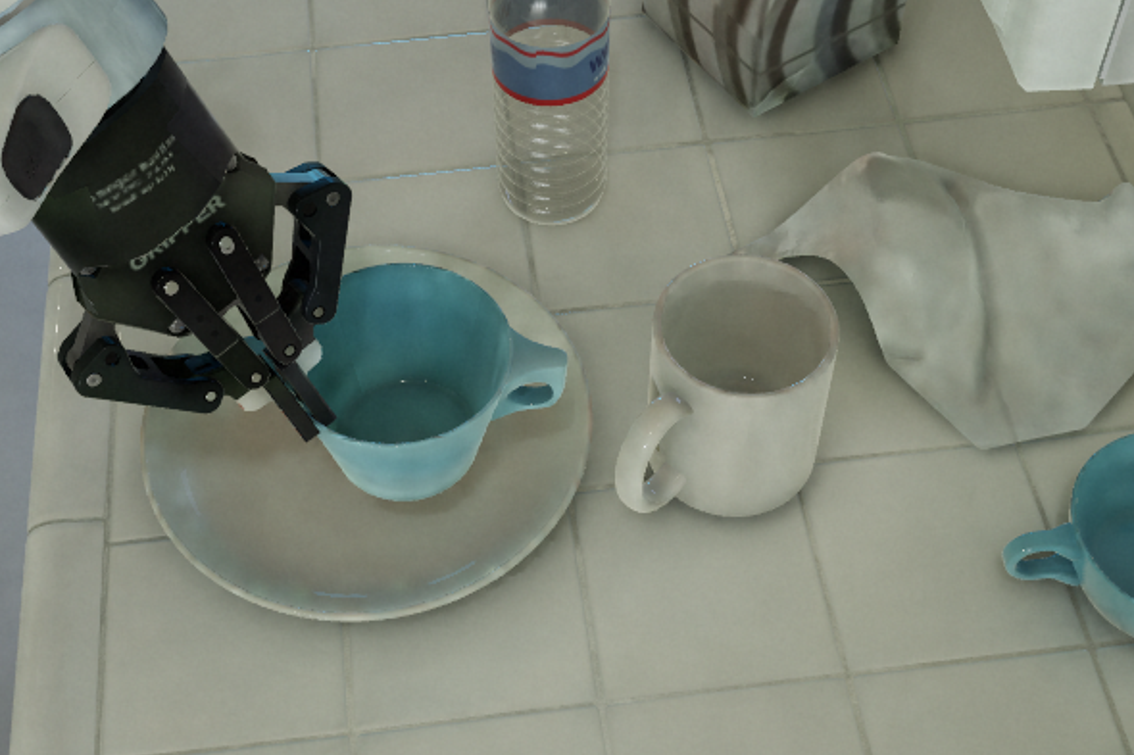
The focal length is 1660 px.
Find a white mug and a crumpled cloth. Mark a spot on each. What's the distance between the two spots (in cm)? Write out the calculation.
White mug: pixel (771, 342), depth: about 80.9 cm
Crumpled cloth: pixel (1017, 298), depth: about 85.5 cm
Offset across the image: about 13.6 cm
Depth offset = 85.5 - 80.9 = 4.6 cm
Total distance = sqrt(offset across the image^2 + depth offset^2) = sqrt(13.6^2 + 4.6^2) = 14.4 cm
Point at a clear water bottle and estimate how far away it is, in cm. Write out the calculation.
Pixel: (542, 0)
Opposite edges: (492, 73), (608, 73)
Size in the image = 608 - 492 = 116 px
Physical size: about 5.9 cm
Distance from the camera = focal length * physical size / size in the image = 1660 * 5.9 / 116 = 84.4 cm
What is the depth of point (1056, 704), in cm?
73.5
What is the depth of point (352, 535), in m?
0.79
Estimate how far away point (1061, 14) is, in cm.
28.6
